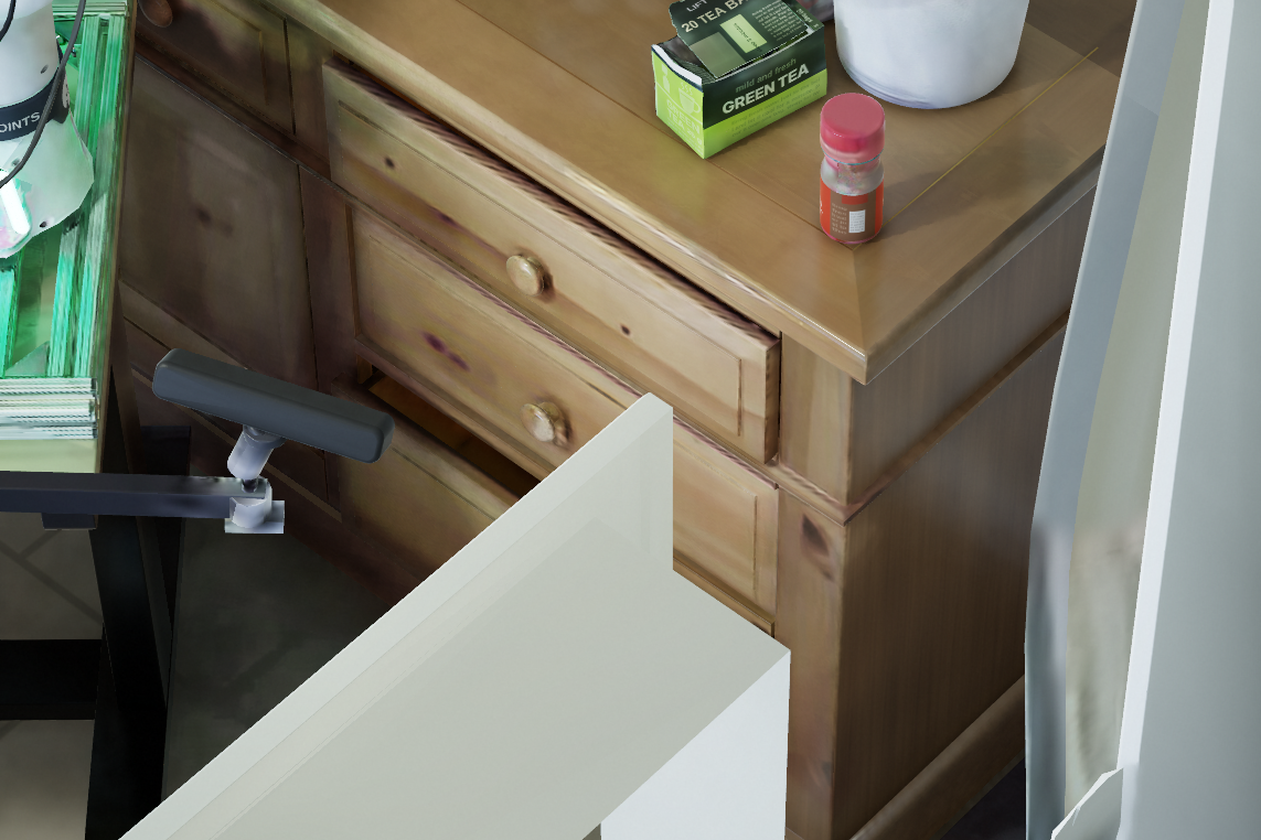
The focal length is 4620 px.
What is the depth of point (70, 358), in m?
3.918
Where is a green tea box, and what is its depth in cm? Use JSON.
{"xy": [757, 85], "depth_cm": 394.7}
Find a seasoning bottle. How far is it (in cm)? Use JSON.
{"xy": [856, 198], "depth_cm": 385.6}
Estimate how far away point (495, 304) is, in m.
4.290
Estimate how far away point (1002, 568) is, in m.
4.422
